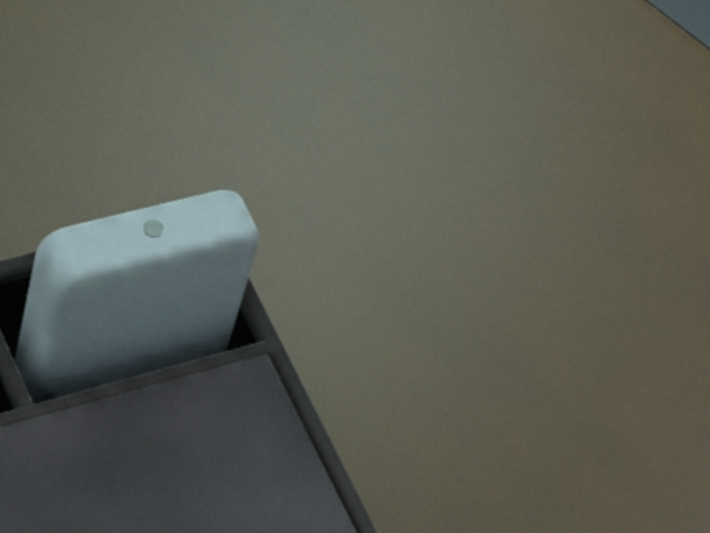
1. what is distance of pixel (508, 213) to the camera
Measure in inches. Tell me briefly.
Pixel (508, 213) sits 35.9 inches from the camera.
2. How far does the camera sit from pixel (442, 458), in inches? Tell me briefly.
In camera coordinates, pixel (442, 458) has a depth of 33.6 inches.
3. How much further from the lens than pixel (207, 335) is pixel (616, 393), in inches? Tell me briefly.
From the camera, pixel (616, 393) is more distant than pixel (207, 335) by 5.1 inches.
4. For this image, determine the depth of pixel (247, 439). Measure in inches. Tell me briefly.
Pixel (247, 439) appears at a camera distance of 28.6 inches.
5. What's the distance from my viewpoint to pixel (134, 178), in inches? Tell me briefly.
Pixel (134, 178) has a depth from the camera of 35.0 inches.
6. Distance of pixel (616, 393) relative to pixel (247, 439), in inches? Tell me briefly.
A string stretched from pixel (247, 439) to pixel (616, 393) would measure 7.3 inches.
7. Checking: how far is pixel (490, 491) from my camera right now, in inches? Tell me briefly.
From the lens, pixel (490, 491) is about 33.5 inches away.
